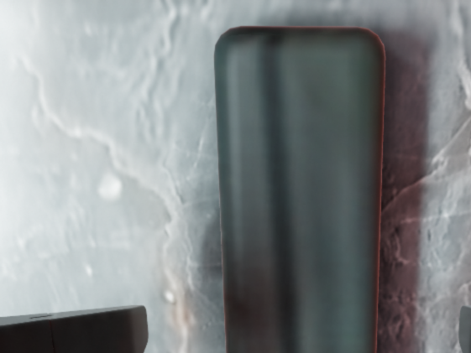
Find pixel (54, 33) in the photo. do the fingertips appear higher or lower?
lower

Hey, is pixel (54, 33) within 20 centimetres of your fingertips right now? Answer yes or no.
yes

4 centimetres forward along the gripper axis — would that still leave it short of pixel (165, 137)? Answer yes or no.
no

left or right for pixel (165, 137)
left

